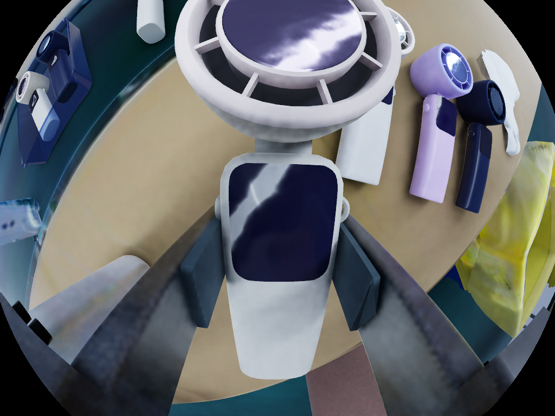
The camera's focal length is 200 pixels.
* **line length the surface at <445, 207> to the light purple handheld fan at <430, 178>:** 7.1 cm
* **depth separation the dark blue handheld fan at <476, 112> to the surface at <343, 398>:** 8.1 cm
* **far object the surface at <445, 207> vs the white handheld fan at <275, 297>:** the surface at <445, 207>
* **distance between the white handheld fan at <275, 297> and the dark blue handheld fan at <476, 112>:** 27.3 cm
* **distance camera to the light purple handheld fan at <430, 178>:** 14.3 cm
